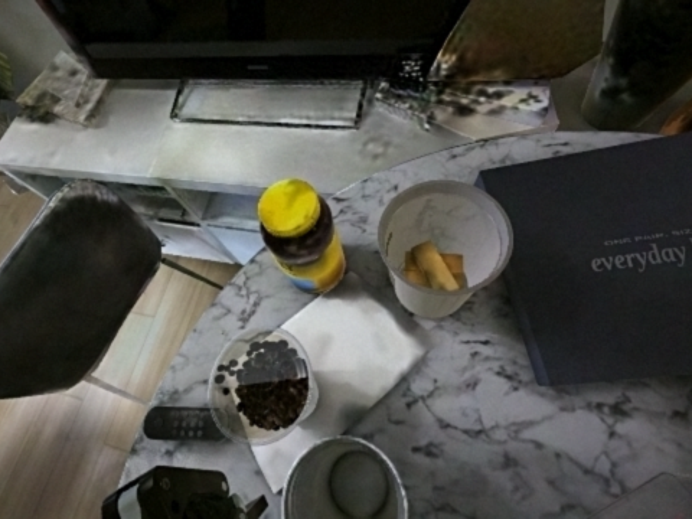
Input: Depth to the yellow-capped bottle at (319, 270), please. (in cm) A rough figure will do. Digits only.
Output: 41
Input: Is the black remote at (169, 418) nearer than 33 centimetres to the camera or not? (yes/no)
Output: No.
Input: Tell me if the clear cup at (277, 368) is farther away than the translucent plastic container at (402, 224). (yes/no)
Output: No.
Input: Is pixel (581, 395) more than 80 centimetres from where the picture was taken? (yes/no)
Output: No.
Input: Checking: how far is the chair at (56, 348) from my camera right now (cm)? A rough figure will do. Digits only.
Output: 65
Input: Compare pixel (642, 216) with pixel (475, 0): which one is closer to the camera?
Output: pixel (642, 216)
